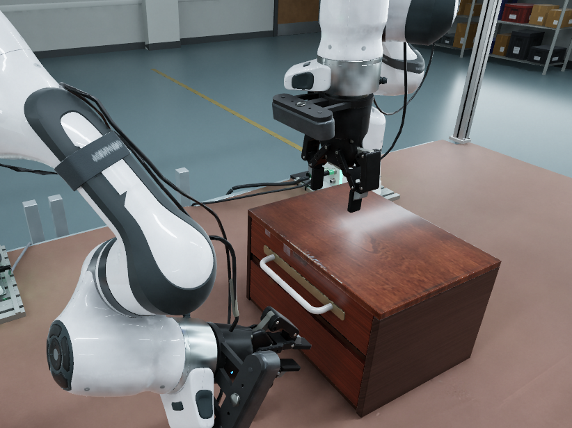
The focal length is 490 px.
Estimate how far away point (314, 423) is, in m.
0.758
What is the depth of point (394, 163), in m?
1.651
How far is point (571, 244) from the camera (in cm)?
120.7
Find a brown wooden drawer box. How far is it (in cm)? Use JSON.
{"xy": [434, 285], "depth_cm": 71.5}
